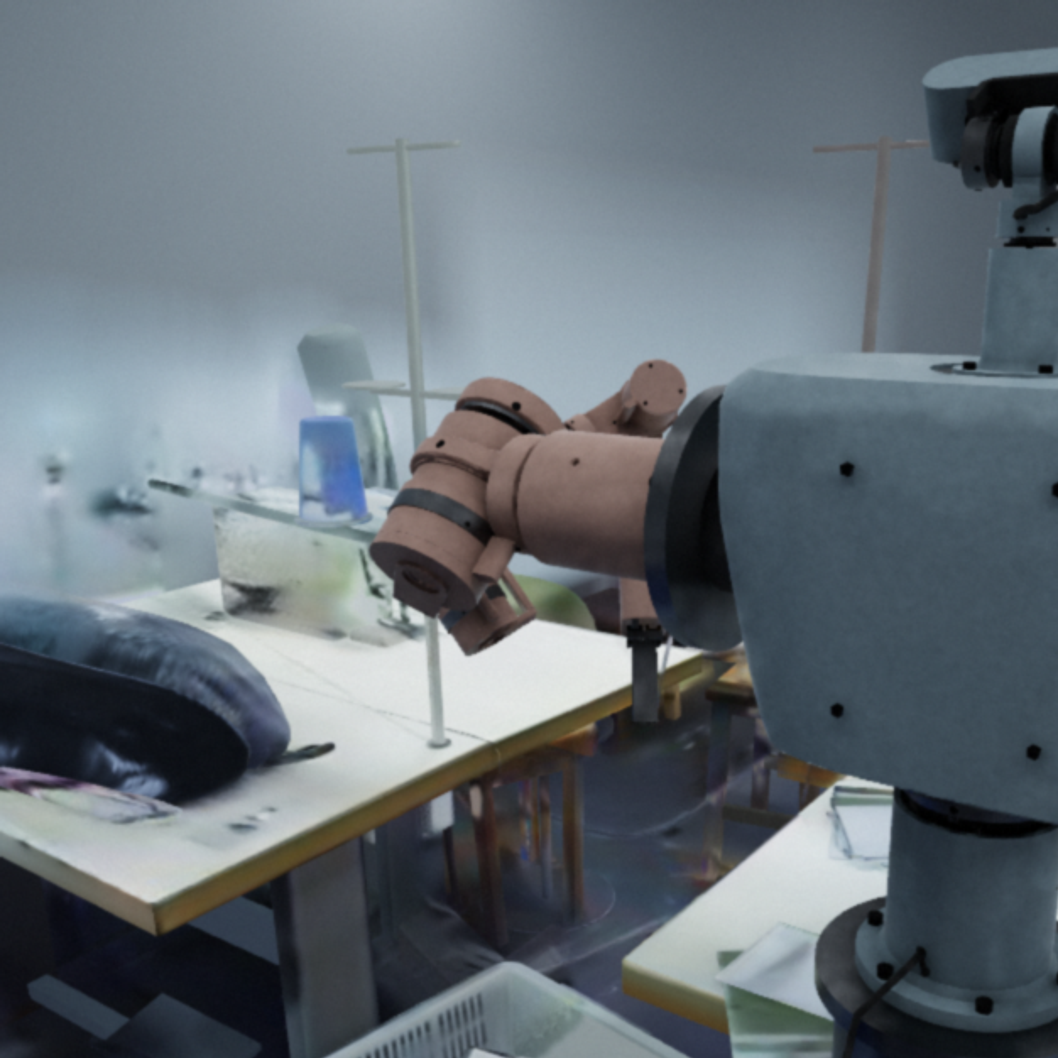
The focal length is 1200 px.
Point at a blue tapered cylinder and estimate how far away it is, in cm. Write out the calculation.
Location: (338, 501)
Edge pixels: (333, 415), (333, 522)
Apparent size = 522 - 415 = 107 px
True size ≈ 13.9 cm
Depth = focal length · true size / apparent size = 1200 · 13.9 / 107 = 155.9 cm
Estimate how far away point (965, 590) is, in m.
0.580
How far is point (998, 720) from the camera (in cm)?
59.0
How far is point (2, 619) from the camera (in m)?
1.800
